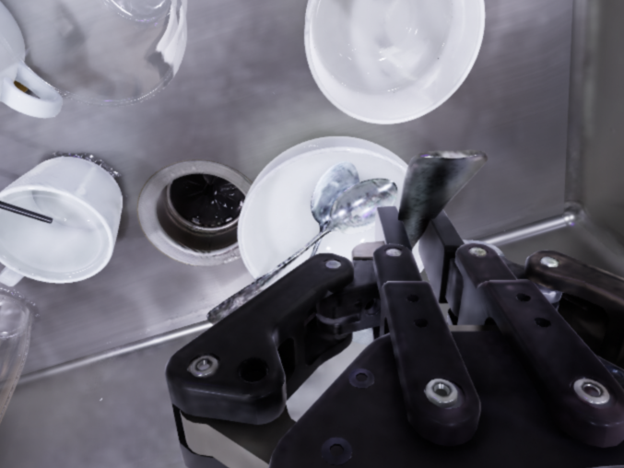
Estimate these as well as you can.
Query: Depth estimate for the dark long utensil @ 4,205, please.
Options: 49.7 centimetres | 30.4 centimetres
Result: 30.4 centimetres
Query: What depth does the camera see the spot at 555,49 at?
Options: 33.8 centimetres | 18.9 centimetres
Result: 33.8 centimetres
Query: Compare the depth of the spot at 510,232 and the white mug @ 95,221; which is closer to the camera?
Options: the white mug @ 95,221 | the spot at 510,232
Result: the white mug @ 95,221
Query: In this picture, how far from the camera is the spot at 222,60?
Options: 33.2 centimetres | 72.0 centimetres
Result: 33.2 centimetres
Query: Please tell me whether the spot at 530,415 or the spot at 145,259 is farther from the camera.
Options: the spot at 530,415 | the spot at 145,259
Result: the spot at 145,259
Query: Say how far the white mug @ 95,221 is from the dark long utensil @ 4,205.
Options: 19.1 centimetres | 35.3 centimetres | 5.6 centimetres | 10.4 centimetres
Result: 5.6 centimetres
